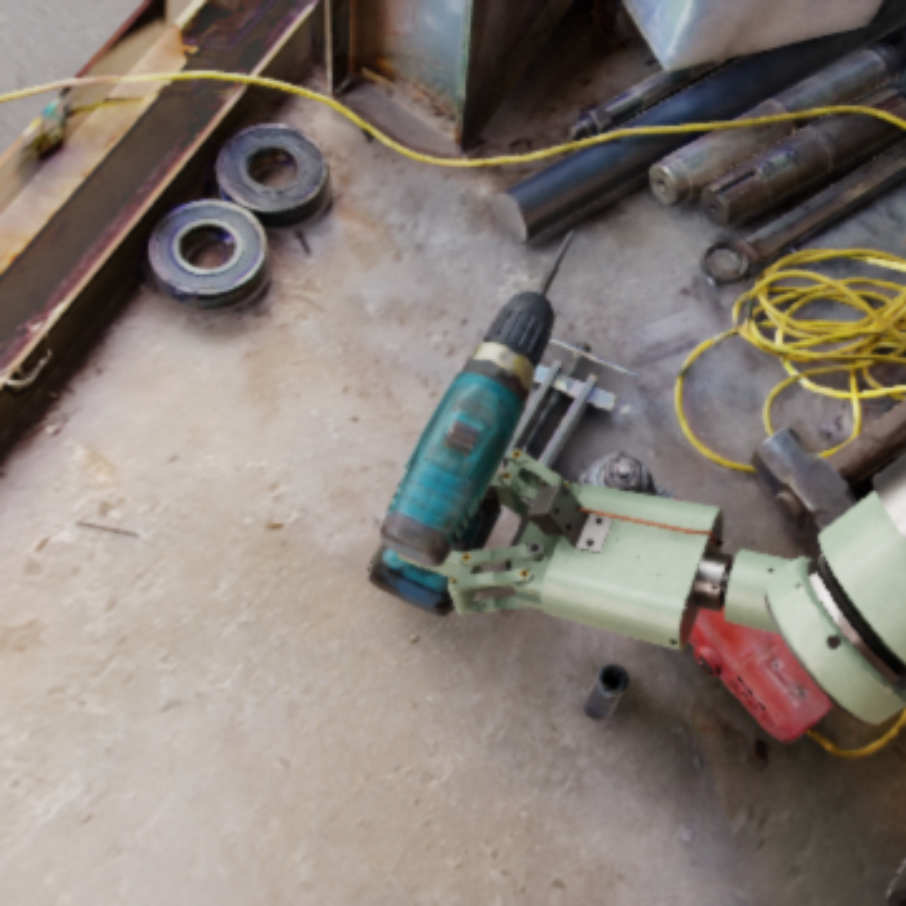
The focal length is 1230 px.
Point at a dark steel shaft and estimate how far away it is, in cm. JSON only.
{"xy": [788, 174], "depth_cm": 113.9}
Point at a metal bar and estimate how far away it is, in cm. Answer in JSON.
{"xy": [683, 179], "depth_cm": 112.2}
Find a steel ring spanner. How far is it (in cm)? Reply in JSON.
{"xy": [809, 220], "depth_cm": 115.7}
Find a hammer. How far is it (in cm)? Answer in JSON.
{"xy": [811, 497], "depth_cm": 99.0}
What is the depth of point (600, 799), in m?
0.907
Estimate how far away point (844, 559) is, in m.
0.429
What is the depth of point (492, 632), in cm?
95.4
